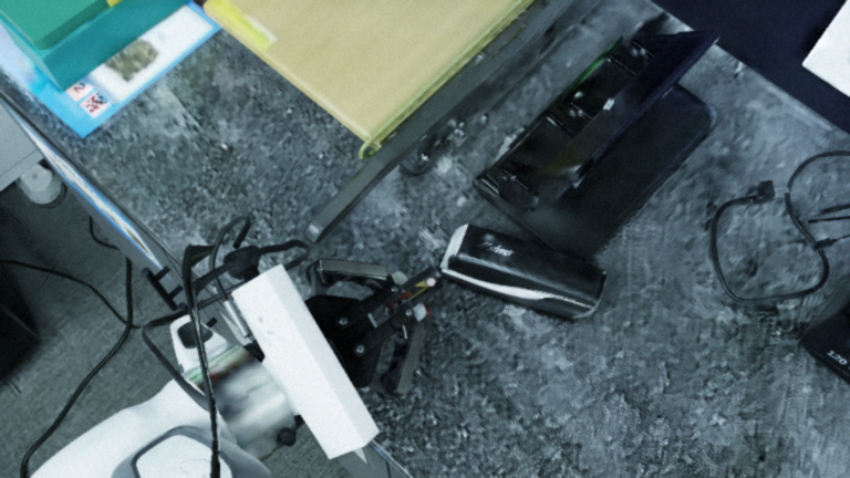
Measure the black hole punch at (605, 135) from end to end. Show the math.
Physical size ≈ 27.5 cm
Edge pixels: (521, 228), (702, 31)
Size in pixels = √((702 - 521)² + (228 - 31)²) = 268 px
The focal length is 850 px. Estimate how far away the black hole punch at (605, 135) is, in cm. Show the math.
Distance from the camera = focal length · physical size / size in pixels = 850 · 27.5 / 268 = 87.2 cm
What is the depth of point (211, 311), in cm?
123.8
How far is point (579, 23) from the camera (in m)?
1.038
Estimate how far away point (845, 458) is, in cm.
82.6
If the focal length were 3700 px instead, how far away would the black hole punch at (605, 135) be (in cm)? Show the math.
Distance from the camera = focal length · physical size / size in pixels = 3700 · 27.5 / 268 = 379.7 cm
